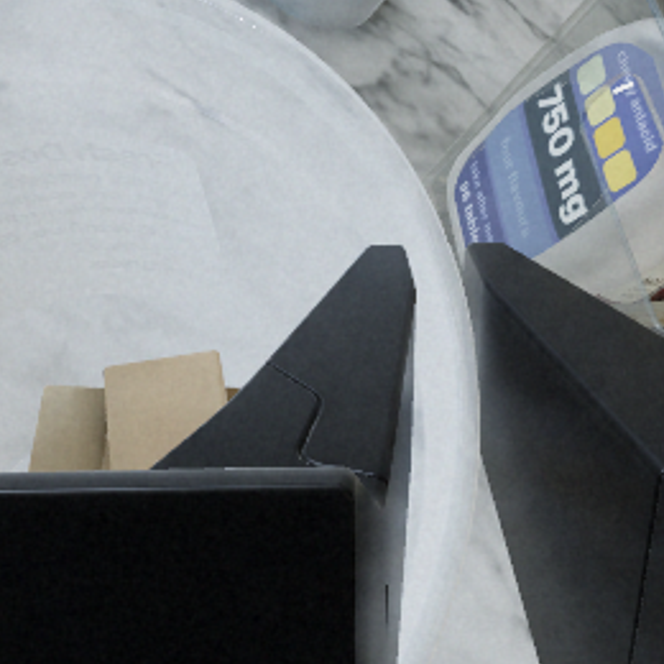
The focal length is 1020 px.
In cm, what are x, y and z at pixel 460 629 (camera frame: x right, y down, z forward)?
(3.9, 8.8, 31.8)

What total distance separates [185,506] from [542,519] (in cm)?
5.4

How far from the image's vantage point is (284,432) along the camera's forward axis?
0.219 ft

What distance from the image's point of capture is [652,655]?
0.066 metres

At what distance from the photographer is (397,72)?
1.377ft

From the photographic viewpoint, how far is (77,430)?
21.7 cm

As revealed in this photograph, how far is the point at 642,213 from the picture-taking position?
0.303 metres

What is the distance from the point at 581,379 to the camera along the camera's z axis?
7.4 cm

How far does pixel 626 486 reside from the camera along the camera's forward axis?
67 mm

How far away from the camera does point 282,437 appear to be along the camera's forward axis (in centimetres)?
6.6

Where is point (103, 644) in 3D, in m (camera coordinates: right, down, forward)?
(-0.009, 0.012, 0.041)

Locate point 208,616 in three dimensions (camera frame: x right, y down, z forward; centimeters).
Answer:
(-0.5, 1.1, 4.0)

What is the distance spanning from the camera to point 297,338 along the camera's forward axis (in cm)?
8.2
